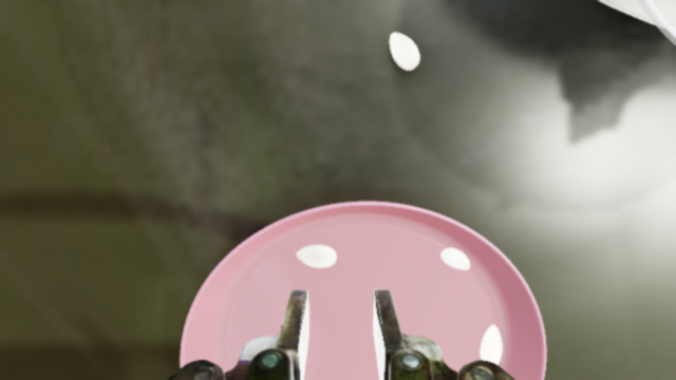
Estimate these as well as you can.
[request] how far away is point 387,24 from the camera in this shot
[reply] 17.0 centimeters
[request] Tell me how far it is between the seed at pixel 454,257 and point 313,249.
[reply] 7.3 centimeters
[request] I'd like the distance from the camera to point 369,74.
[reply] 17.5 centimeters
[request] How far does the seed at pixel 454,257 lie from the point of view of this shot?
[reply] 19.1 centimeters
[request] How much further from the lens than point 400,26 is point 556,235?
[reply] 2.6 centimeters
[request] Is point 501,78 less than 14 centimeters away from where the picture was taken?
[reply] No
